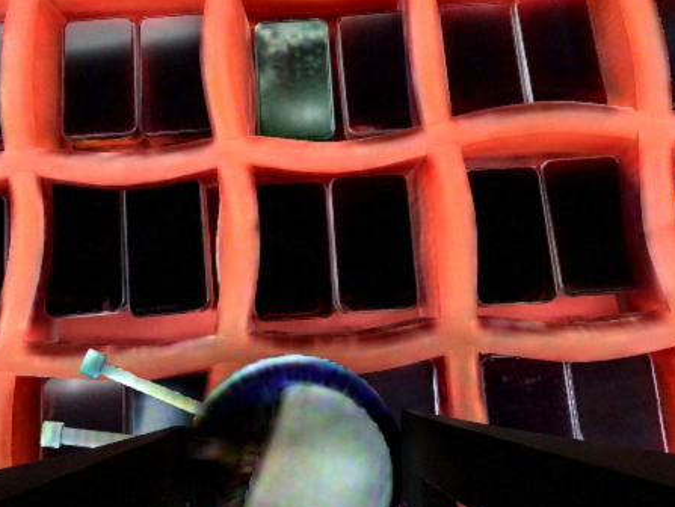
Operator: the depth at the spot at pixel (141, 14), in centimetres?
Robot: 14.4 centimetres.
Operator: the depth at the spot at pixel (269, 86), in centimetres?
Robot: 13.8 centimetres.
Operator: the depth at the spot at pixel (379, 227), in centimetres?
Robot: 13.4 centimetres.
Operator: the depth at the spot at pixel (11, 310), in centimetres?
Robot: 11.4 centimetres.
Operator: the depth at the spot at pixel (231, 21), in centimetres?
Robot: 13.1 centimetres.
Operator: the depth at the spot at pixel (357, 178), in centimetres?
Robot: 13.6 centimetres.
